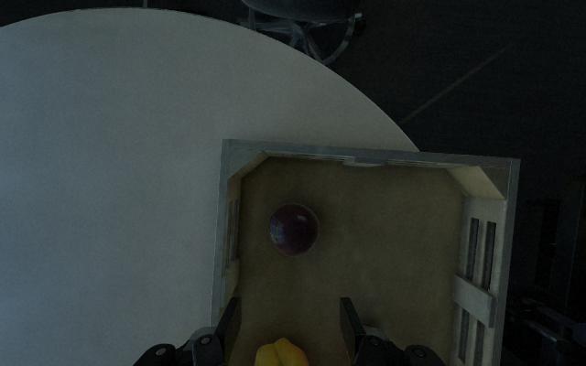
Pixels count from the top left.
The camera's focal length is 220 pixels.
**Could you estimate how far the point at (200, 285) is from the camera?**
About 26.9 cm.

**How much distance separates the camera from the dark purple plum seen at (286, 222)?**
About 21.1 cm.

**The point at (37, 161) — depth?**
About 26.7 cm.

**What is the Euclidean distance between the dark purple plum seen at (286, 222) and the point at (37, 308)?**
About 33.7 cm.

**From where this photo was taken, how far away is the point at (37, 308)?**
About 27.2 cm.

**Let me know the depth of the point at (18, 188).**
About 26.8 cm.

